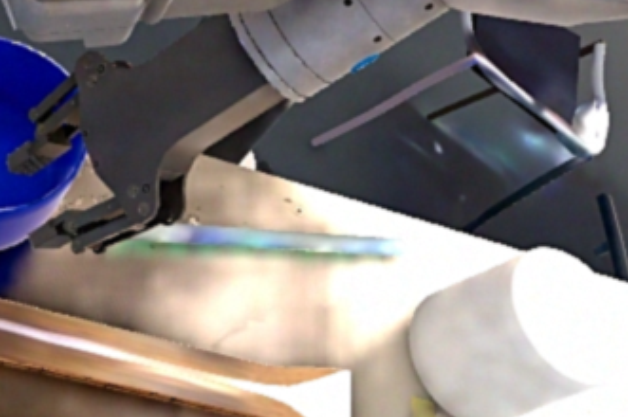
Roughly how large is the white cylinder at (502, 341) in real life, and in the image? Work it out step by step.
Real span ≈ 13.7 cm
Opposite edges: (417, 374), (614, 299)
Apparent span = √((614 - 417)² + (374 - 299)²) = 211 px
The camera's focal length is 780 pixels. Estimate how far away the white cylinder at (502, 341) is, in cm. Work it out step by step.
Depth = focal length · real span / apparent span = 780 · 13.7 / 211 = 50.6 cm
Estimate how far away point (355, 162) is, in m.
1.847
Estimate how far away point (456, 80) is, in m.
2.164
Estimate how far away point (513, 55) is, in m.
1.404
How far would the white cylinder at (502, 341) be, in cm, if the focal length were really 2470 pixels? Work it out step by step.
Depth = focal length · real span / apparent span = 2470 · 13.7 / 211 = 160.4 cm
